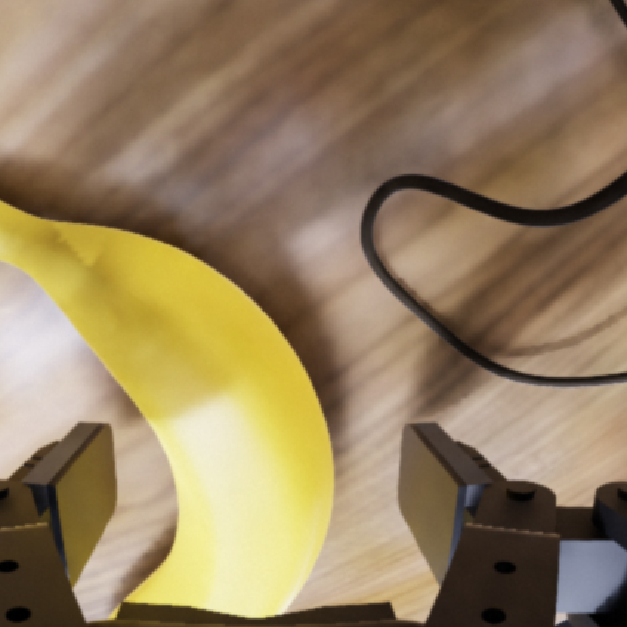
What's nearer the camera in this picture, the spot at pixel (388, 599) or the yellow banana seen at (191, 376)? The yellow banana seen at (191, 376), I think.
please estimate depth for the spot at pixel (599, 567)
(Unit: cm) Somewhere near 7.5 centimeters.
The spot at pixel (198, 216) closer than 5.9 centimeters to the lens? No.
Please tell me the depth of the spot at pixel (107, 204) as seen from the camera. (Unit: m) Looks like 0.107 meters.
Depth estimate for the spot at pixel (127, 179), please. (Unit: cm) 10.5 centimeters from the camera.
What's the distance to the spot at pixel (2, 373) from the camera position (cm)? Roughly 12.4 centimeters.
